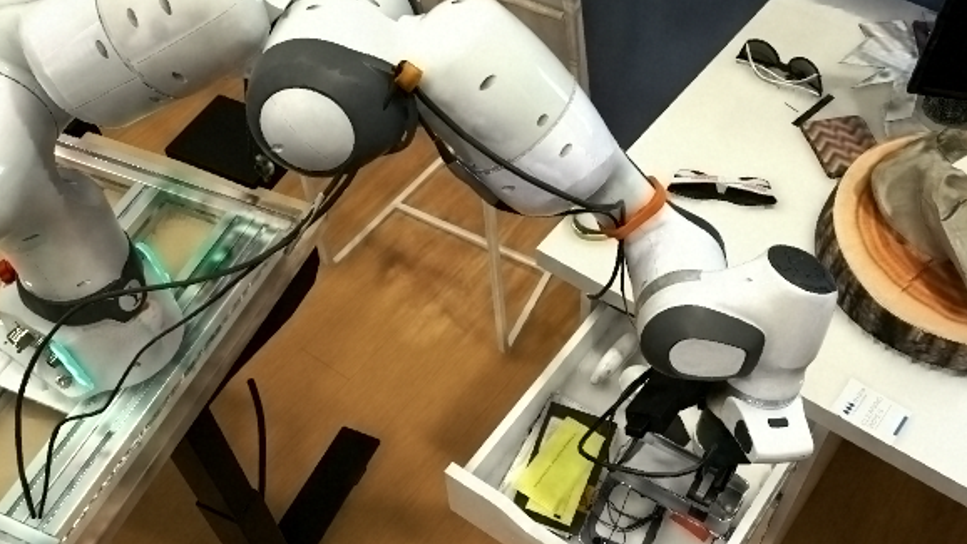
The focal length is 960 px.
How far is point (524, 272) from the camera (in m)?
2.178
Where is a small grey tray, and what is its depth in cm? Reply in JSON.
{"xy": [633, 481], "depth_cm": 113.0}
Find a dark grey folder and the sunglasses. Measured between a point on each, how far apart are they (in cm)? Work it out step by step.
Dark grey folder: at (517, 499), depth ≈ 118.4 cm
Sunglasses: at (805, 71), depth ≈ 137.8 cm
Offset across the image ≈ 72.1 cm
Depth offset = 137.8 - 118.4 = 19.4 cm
Straight-line distance = √(offset across the image² + depth offset²) = √(72.1² + 19.4²) = 74.7 cm
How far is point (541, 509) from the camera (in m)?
1.168
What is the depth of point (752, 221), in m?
1.256
